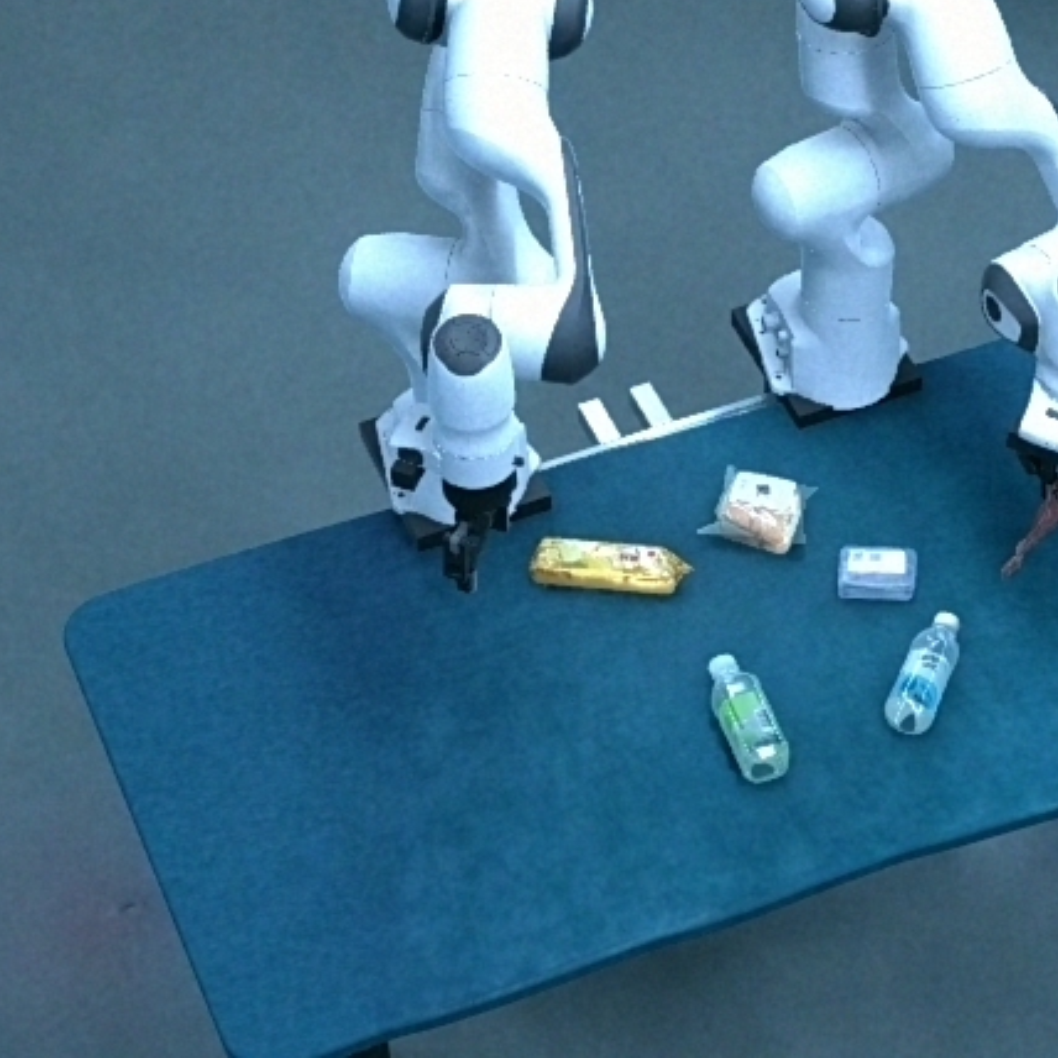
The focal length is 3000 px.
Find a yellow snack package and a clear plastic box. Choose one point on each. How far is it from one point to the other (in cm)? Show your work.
Yellow snack package: at (606, 559), depth ≈ 352.5 cm
Clear plastic box: at (876, 577), depth ≈ 351.9 cm
Offset across the image ≈ 31.7 cm
Depth offset = 352.5 - 351.9 = 0.6 cm
Distance = √(offset across the image² + depth offset²) = √(31.7² + 0.6²) = 31.7 cm
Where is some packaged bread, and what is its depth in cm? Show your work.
Pixel: (755, 522)
Edges: (719, 500), (803, 521)
Span in the image = √((803 - 719)² + (521 - 500)²) = 87 px
True span ≈ 11.0 cm
Depth = focal length · true span / span in the image = 3000 · 11.0 / 87 = 379.3 cm
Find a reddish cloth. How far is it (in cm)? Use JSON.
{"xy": [1044, 525], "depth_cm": 345.8}
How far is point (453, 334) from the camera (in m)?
2.984
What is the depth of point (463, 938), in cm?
320.8
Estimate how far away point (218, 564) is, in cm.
354.6
